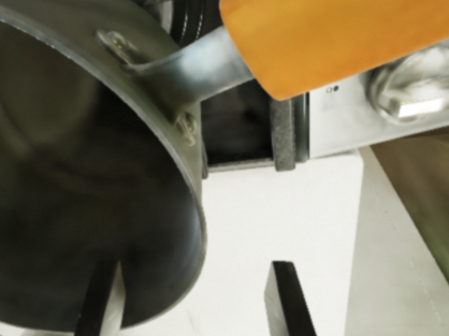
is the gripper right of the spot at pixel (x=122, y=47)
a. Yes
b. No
a
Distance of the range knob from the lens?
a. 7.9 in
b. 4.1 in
a
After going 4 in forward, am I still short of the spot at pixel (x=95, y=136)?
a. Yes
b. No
a
